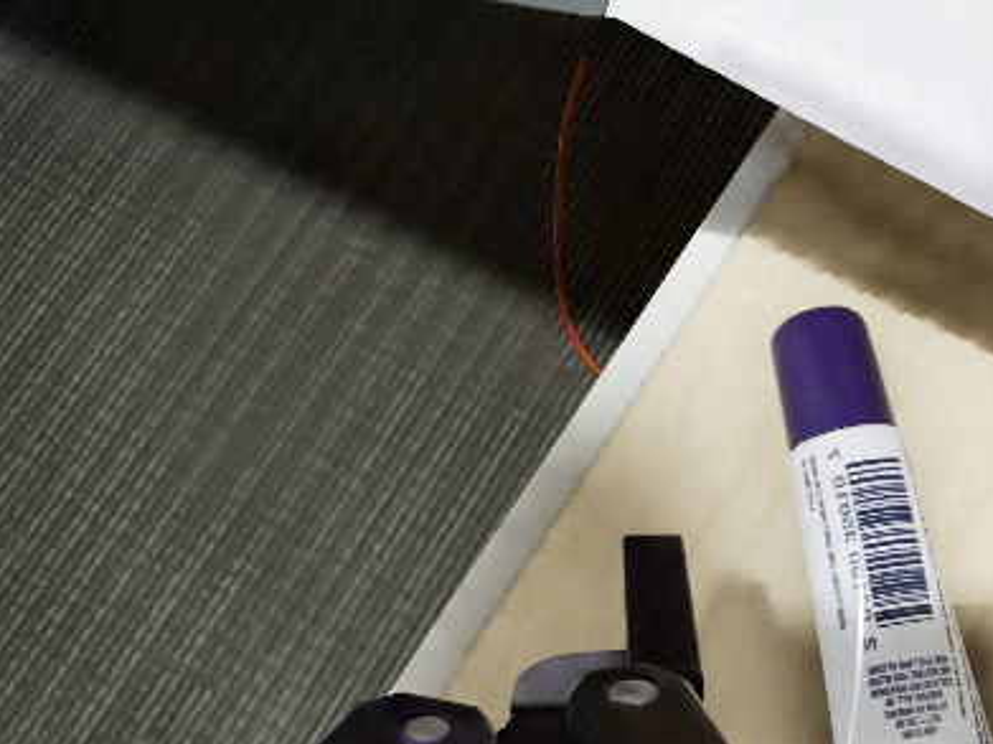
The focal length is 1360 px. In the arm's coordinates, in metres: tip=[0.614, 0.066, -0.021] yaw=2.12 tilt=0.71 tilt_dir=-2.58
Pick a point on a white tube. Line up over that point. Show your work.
White tube: pixel (920, 742)
Where the gripper would land: (807, 669)
Gap right in the image ≈ 0.015 m
Gap up in the image ≈ -0.012 m
Image right, in the arm's axes = (cos(yaw), sin(yaw)) = (cos(2.12), sin(2.12)) = (-0.522, 0.853)
Image up, in the arm's axes = (-sin(yaw), cos(yaw)) = (-0.853, -0.522)
Move = gap right × image right + gap up × image up = 0.015 × (-0.522, 0.853) + (-0.012) × (-0.853, -0.522) = (0.002, 0.019) m
Goal = tip + move = (0.614, 0.066) + (0.002, 0.019) = (0.616, 0.085) m
Distance to move = √(0.002² + 0.019²) = 0.019 m
Lined up before the move (within 0.02 m)? 0.019 < 0.02, so yes
